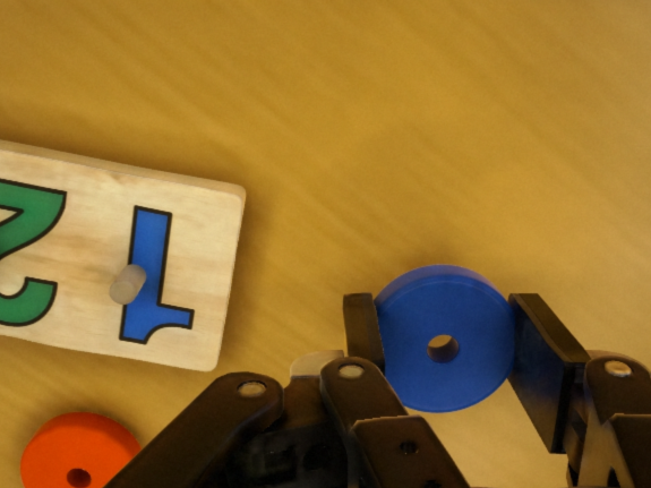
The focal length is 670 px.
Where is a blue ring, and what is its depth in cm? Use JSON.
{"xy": [413, 307], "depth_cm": 15.7}
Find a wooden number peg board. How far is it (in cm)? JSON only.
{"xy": [172, 249], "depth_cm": 17.8}
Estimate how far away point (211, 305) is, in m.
0.18
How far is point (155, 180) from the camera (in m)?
0.17
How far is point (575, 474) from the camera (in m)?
0.13
